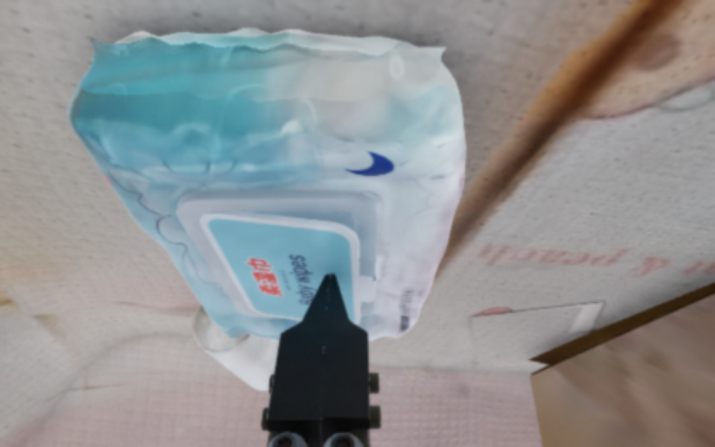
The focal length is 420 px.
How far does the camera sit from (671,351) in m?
0.26

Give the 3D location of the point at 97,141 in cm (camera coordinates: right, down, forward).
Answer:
(-6.7, -2.1, 10.8)

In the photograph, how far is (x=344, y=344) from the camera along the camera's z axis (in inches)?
4.52

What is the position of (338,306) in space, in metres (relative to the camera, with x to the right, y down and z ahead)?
(-0.006, 0.026, 0.130)

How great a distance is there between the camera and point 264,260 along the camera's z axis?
149 mm

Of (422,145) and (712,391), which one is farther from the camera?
(712,391)

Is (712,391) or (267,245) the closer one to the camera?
(267,245)

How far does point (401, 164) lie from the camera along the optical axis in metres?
0.11

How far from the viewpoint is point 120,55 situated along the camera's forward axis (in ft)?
0.37

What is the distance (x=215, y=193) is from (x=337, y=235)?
3.8 cm

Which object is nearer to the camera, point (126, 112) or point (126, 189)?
point (126, 112)

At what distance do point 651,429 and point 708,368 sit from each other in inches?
2.10

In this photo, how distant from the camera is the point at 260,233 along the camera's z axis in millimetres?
134

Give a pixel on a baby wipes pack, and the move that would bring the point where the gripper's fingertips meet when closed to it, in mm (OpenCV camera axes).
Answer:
(384, 157), offset (16, -36, -43)

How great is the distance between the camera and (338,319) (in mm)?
124

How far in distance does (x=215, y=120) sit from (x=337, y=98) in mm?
31

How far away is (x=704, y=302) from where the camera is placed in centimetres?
24.3

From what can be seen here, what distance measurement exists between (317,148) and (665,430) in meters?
0.28
